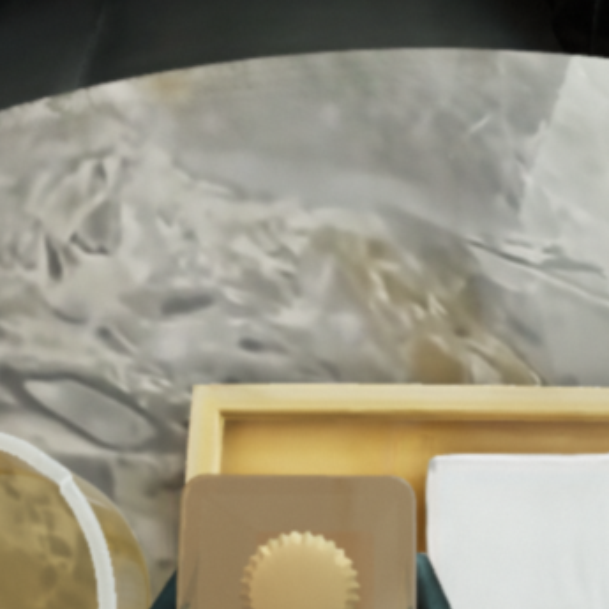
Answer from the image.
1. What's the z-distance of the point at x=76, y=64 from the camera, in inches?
About 30.8 in
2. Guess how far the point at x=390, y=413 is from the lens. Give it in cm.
About 19.1 cm
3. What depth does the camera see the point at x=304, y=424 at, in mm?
About 198 mm
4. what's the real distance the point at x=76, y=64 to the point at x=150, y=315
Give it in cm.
About 70.8 cm
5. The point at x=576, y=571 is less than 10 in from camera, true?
Yes
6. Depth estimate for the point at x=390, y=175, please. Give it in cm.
About 25.9 cm
